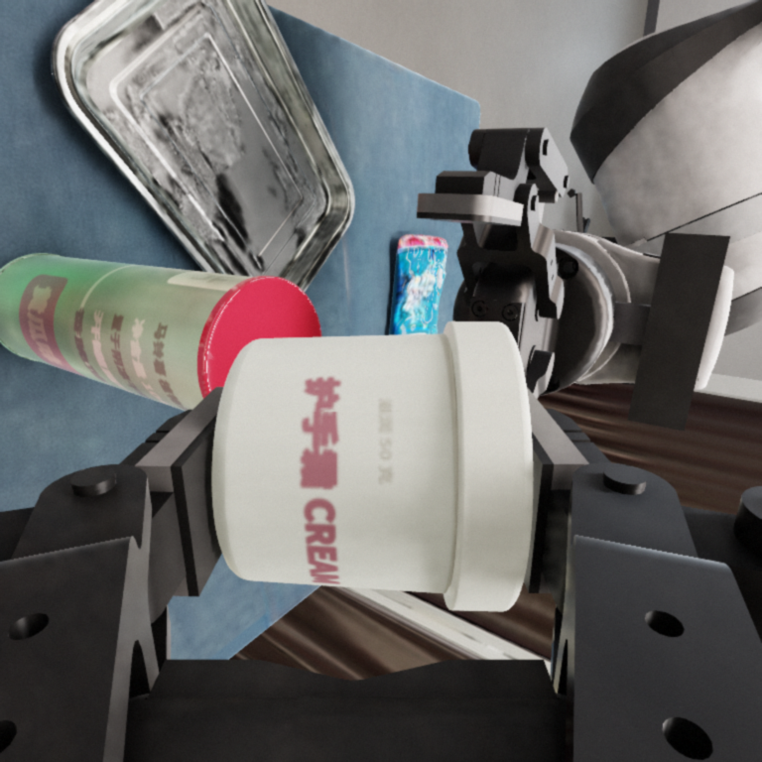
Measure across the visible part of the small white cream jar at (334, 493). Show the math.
Physical size ≈ 4.2 cm
Edge pixels: (334, 336), (334, 586)
Apparent size = 586 - 336 = 250 px
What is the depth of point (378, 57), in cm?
55.4
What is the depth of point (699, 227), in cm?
29.3
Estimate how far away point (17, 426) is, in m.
0.330
